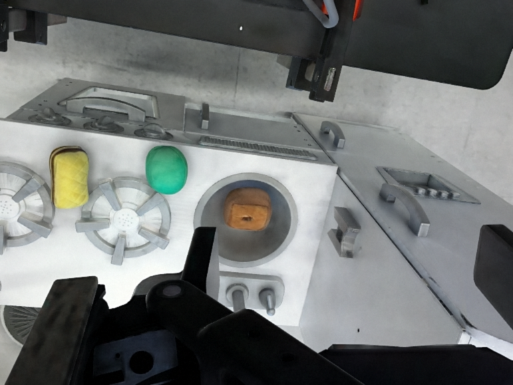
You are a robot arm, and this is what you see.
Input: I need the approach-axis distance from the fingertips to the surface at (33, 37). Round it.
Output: ~12 in
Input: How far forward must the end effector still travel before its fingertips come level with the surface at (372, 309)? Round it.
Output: ~13 in
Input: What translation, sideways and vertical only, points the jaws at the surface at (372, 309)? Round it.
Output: 4 in to the right, 10 in down
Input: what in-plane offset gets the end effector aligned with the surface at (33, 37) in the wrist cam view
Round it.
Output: 9 in to the left, 2 in up
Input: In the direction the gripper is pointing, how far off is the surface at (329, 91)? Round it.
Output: ~10 in
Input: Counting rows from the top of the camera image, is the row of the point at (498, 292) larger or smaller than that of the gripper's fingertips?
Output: larger
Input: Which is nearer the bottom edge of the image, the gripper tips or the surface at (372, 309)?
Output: the surface at (372, 309)
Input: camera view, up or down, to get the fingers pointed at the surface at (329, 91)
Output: up
